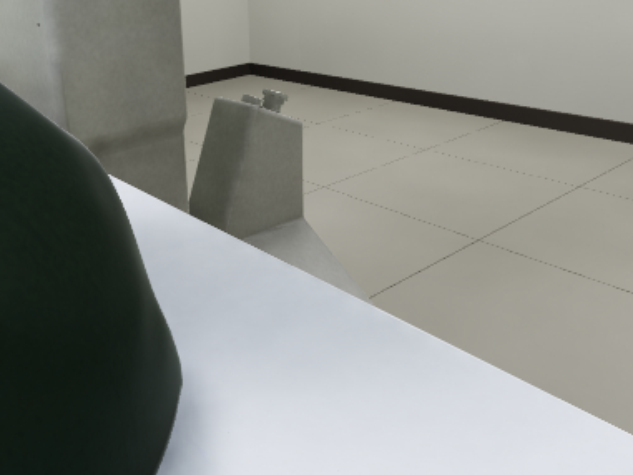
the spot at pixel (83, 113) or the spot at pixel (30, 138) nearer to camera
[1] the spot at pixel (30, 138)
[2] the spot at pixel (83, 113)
1
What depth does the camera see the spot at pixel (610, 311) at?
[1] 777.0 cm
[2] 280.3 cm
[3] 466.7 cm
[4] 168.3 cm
4
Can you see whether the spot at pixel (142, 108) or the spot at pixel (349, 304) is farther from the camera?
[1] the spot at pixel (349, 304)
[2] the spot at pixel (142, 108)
2
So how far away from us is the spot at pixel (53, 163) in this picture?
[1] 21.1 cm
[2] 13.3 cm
2
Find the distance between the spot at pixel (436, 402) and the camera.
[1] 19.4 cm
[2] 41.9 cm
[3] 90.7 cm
1
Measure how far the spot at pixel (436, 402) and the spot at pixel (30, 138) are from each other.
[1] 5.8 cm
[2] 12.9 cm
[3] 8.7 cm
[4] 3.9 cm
2
